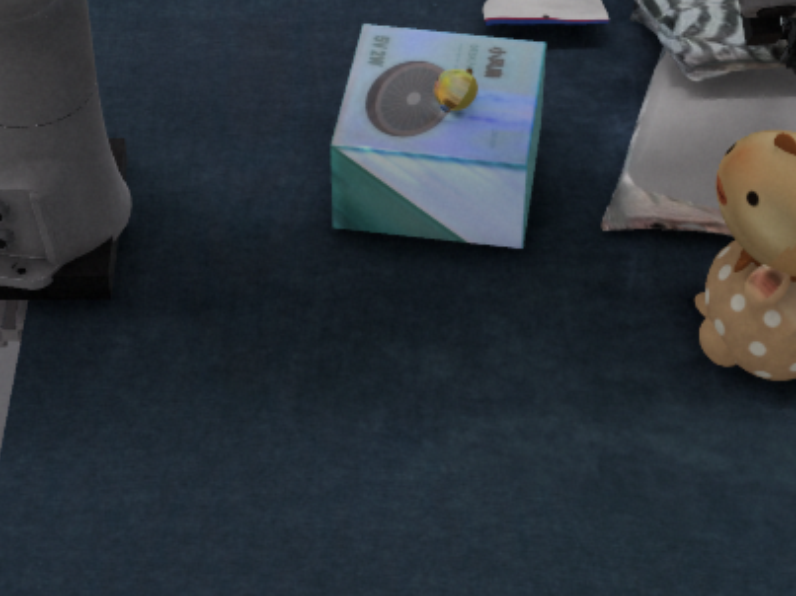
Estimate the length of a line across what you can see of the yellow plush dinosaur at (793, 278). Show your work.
Actual size ≈ 20.0 cm
Endpoints: (793, 132), (793, 378)
Size in the image = 378 - 132 = 246 px
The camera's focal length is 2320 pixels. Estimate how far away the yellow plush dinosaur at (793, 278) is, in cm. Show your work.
Distance = focal length · actual size / size in the image = 2320 · 20.0 / 246 = 188.6 cm
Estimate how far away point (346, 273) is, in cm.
193.3
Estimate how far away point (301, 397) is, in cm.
183.2
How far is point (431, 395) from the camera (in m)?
1.83
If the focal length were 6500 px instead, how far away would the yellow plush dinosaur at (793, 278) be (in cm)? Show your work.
Distance = focal length · actual size / size in the image = 6500 · 20.0 / 246 = 528.5 cm
